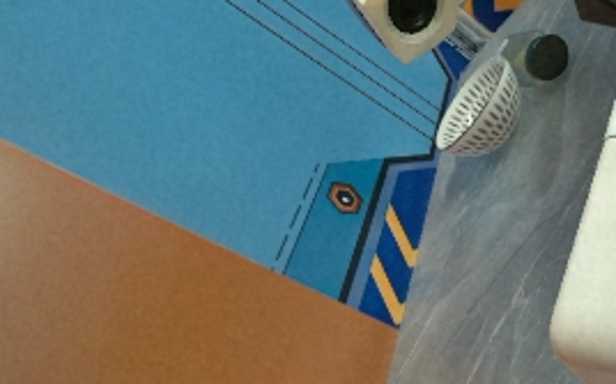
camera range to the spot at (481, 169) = 54.8 centimeters
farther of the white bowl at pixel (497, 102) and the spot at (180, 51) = The spot at (180, 51)
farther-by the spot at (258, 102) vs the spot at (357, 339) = 13.1 centimeters
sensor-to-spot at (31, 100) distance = 52.9 centimeters
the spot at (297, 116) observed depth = 65.0 centimeters
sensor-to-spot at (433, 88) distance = 80.5 centimeters
